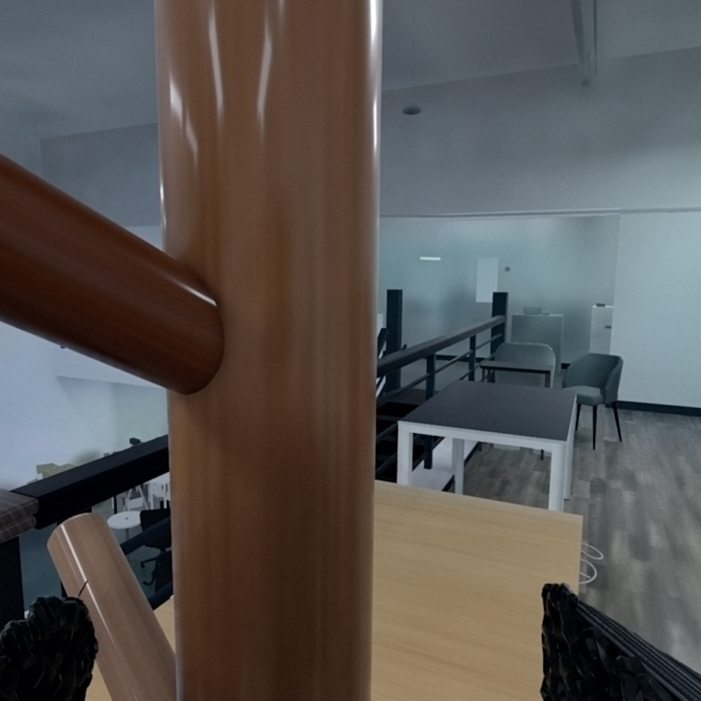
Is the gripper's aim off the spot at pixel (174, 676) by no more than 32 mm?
no
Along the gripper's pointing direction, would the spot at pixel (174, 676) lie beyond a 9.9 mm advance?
yes
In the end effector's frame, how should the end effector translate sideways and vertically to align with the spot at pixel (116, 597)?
left 52 mm / down 28 mm
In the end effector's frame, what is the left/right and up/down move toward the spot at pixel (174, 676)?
left 35 mm / down 39 mm
